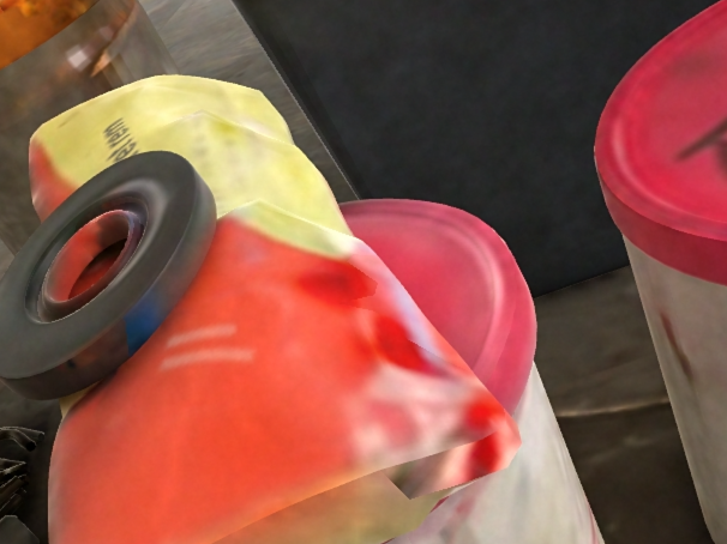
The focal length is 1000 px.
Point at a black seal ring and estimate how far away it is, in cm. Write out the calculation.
Pixel: (50, 338)
Endpoints: (6, 384), (193, 166)
Span in the image = sqrt((193 - 6)^2 + (384 - 166)^2) = 287 px
True span ≈ 5.1 cm
Depth = focal length * true span / span in the image = 1000 * 5.1 / 287 = 17.8 cm
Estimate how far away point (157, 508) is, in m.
0.140
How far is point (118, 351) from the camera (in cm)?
16.4
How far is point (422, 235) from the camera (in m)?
0.210
